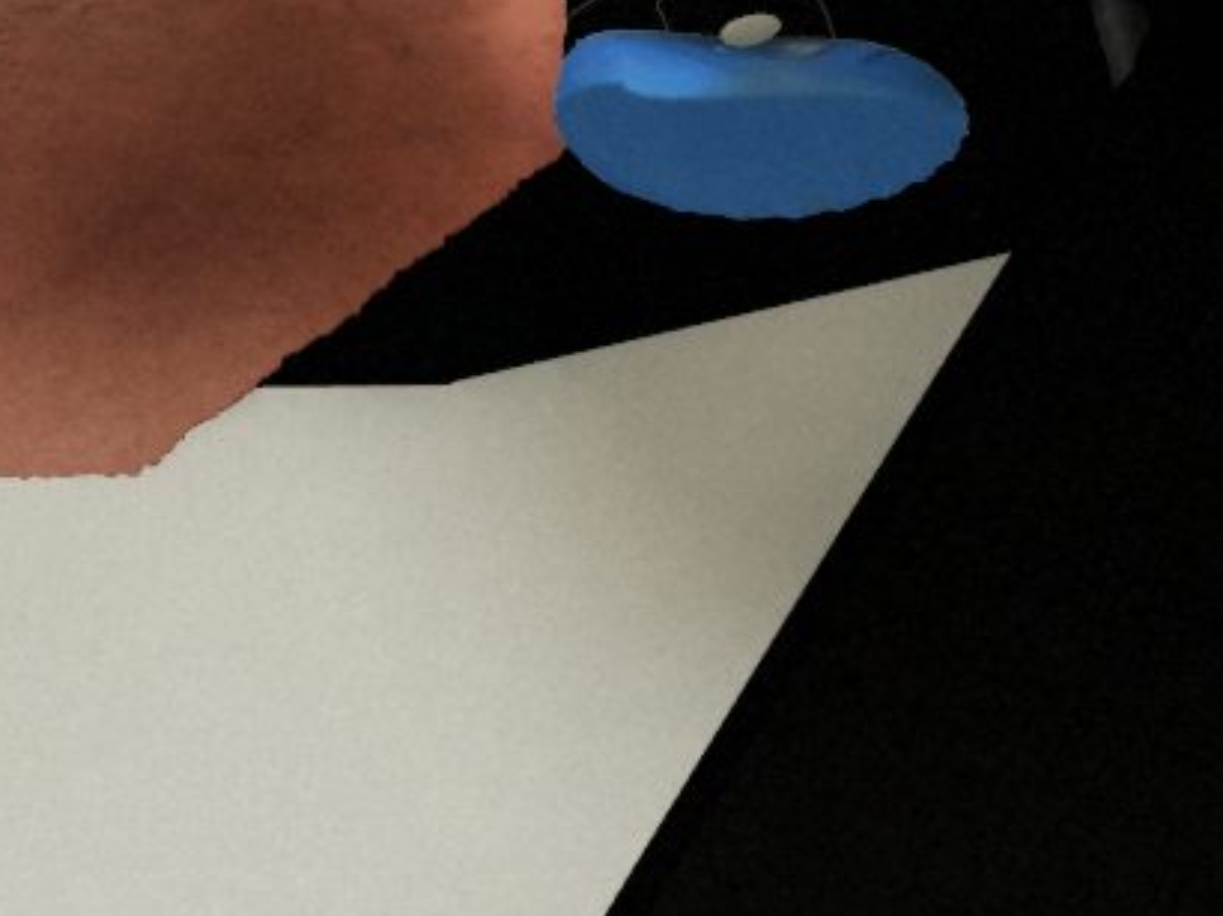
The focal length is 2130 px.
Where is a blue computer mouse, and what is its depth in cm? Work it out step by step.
Location: (660, 126)
Opposite edges: (555, 127), (963, 106)
Apparent size = √((963 − 555)² + (127 − 106)²) = 409 px
Physical size ≈ 13.0 cm
Distance = focal length × physical size / apparent size = 2130 × 13.0 / 409 = 67.7 cm
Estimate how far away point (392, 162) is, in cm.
67.6
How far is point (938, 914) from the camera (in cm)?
50.4
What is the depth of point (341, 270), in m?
0.65
